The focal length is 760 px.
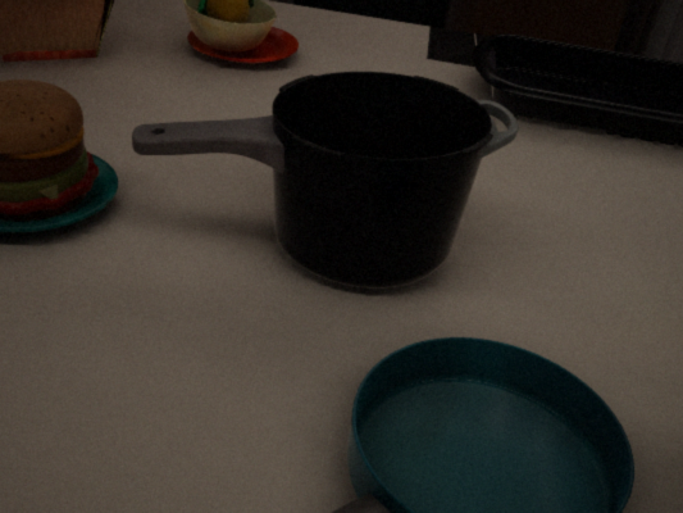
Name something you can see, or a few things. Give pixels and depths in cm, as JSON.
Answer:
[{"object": "cream bowl", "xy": [228, 36], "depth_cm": 65.6}, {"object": "toy burger", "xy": [13, 140], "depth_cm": 39.8}, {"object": "black saucepan", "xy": [391, 201], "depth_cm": 37.7}, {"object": "black tray", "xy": [674, 109], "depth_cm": 70.7}]

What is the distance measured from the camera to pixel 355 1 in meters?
2.43

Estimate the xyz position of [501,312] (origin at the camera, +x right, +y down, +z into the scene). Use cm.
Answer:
(8.8, 3.1, 41.9)

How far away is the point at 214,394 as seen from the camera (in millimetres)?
342

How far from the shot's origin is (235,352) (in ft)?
1.20

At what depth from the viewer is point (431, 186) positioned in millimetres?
377

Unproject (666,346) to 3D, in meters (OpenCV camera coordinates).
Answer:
(0.177, 0.049, 0.411)

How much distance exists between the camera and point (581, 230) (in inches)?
19.88

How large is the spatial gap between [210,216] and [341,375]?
0.15m

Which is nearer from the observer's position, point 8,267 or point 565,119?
point 8,267

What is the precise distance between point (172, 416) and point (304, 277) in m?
0.12

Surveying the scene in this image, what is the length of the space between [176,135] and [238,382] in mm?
131

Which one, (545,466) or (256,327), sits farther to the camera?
(256,327)

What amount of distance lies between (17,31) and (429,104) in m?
0.35

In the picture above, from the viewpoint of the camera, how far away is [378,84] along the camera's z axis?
1.502 feet

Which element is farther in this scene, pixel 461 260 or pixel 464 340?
pixel 461 260

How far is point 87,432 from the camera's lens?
315 mm

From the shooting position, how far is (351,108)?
464 mm
